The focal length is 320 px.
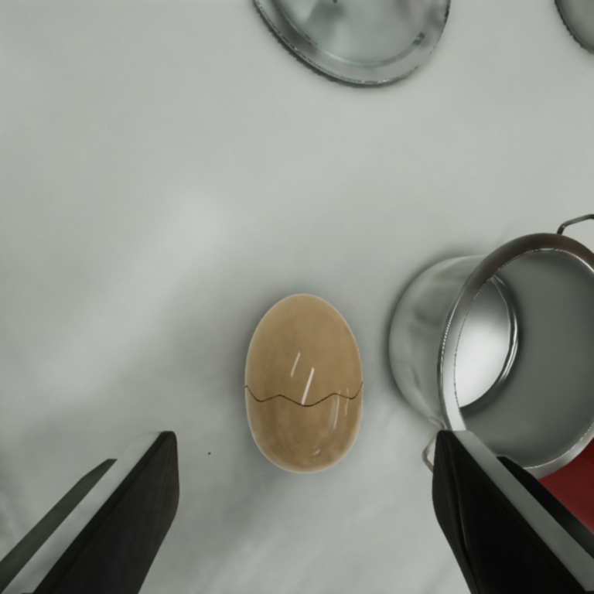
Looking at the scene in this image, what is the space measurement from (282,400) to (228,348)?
0.140 feet

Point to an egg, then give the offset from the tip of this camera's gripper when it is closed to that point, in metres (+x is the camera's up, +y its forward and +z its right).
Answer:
(318, 336), offset (0.025, 0.024, 0.005)

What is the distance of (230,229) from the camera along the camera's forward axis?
0.13 meters

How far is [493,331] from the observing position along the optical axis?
175 millimetres

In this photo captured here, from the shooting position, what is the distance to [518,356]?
177mm

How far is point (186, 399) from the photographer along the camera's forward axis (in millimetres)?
129

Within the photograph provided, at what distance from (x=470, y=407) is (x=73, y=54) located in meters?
0.23

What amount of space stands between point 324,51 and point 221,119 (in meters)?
0.05

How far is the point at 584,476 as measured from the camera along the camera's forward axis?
158 mm

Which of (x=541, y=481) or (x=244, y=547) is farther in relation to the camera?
(x=541, y=481)

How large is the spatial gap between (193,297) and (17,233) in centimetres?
6.2

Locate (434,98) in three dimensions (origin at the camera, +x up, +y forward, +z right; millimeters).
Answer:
(97, 155, 67)

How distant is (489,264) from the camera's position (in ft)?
0.38

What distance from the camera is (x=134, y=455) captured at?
0.06 meters

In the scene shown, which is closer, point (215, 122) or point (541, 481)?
point (215, 122)

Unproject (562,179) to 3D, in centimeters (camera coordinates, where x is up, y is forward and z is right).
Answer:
(6.9, 18.5, 15.5)

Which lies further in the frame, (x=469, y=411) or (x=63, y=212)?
(x=469, y=411)

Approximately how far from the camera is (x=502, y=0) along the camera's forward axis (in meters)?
0.16
